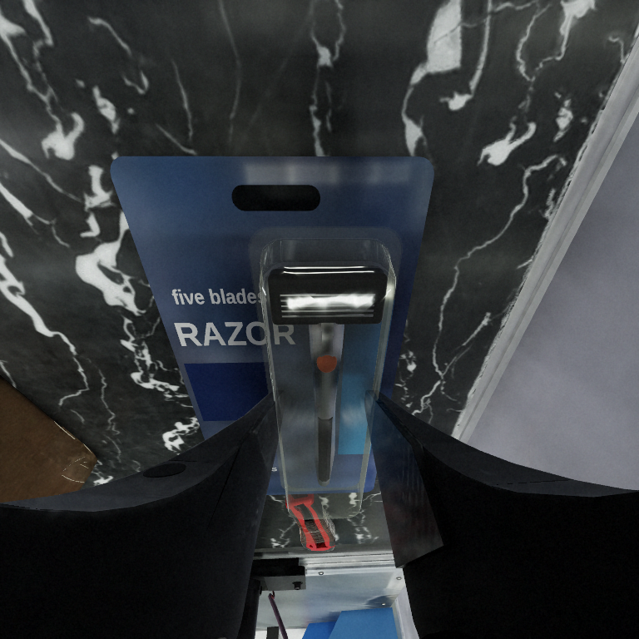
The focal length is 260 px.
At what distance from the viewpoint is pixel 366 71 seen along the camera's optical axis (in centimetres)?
10.2

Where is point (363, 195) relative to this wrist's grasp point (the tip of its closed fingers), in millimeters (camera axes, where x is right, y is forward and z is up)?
(12, -37, 74)

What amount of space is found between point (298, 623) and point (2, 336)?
909mm

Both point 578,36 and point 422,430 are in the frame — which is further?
point 578,36

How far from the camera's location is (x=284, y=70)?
0.100 meters

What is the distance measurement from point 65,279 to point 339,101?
0.548 ft

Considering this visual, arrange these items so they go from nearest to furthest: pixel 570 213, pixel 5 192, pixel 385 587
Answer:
pixel 5 192 → pixel 570 213 → pixel 385 587

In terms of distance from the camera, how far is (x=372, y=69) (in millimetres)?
101

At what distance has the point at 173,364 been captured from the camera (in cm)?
17.8

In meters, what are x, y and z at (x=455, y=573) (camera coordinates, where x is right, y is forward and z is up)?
(0.028, 0.054, -0.053)

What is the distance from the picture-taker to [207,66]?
99mm

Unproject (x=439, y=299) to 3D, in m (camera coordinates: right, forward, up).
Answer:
(0.074, 0.158, 0.012)

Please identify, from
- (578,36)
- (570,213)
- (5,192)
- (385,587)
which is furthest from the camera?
(385,587)

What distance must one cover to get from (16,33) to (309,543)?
1.472ft

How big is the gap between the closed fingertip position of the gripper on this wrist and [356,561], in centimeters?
48.0

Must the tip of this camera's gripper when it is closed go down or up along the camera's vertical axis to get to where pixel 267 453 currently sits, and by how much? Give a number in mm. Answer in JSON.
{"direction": "down", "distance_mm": 19}

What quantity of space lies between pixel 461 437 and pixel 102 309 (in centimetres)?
34.6

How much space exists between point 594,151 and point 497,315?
0.091 m

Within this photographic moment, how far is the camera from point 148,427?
8.39 inches

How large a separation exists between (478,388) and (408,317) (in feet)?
0.349

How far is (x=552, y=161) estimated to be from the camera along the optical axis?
0.121m

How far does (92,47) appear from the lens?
3.74 inches

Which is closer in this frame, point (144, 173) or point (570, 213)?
point (144, 173)

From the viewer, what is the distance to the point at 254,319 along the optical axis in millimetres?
110

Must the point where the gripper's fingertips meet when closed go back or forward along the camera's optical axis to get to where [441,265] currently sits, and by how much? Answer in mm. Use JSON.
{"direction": "forward", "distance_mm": 22}

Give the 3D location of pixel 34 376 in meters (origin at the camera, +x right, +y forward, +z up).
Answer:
(-0.197, 0.179, -0.039)

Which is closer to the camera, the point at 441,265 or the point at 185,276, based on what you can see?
the point at 185,276
